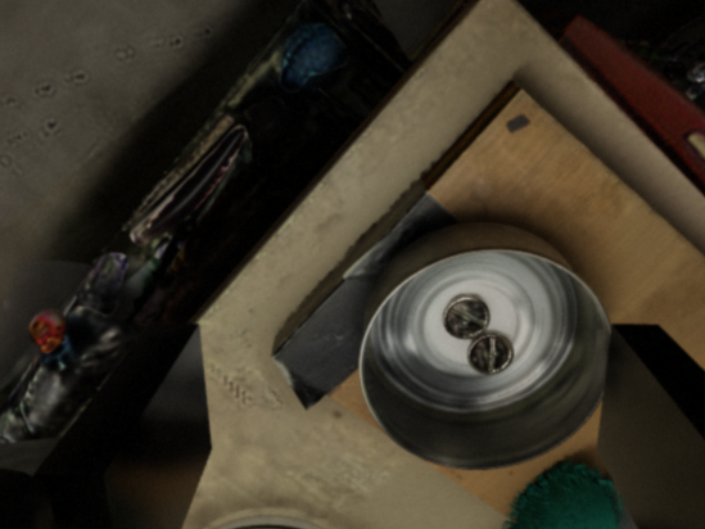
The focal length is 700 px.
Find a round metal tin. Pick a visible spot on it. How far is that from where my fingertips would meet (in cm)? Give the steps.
Where the fingertips would meet: at (401, 372), depth: about 10.6 cm
Round metal tin: at (565, 353), depth: about 27.6 cm
Forward = object depth - fingertip depth = 27.6 - 10.6 = 17.0 cm
Right of the fingertips: about 7.0 cm
Down from the fingertips: about 1.3 cm
Distance = sqrt(forward^2 + right^2 + down^2) = sqrt(17.0^2 + 7.0^2 + 1.3^2) = 18.4 cm
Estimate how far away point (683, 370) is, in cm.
8.3
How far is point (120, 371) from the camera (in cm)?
8.3
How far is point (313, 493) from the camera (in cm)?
33.0
